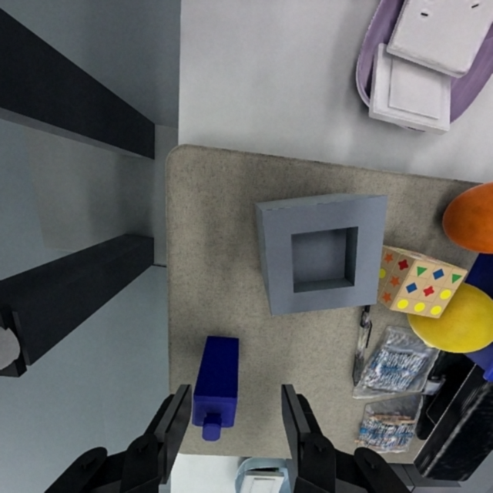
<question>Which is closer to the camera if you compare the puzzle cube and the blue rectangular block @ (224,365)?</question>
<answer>puzzle cube</answer>
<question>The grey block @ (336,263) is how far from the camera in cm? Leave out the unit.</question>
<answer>15.8</answer>
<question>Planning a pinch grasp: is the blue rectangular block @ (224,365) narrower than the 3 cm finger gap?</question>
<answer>No</answer>
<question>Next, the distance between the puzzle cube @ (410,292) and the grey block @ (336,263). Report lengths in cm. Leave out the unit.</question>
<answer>8.7</answer>
